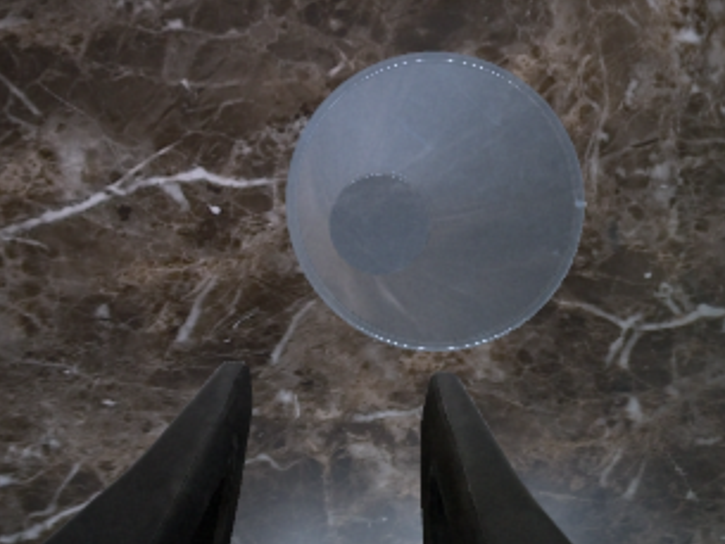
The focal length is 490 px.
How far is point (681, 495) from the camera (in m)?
0.278
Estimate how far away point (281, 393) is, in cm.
27.1
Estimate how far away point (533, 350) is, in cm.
27.6
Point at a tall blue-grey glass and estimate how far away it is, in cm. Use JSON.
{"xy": [419, 236], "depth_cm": 27.1}
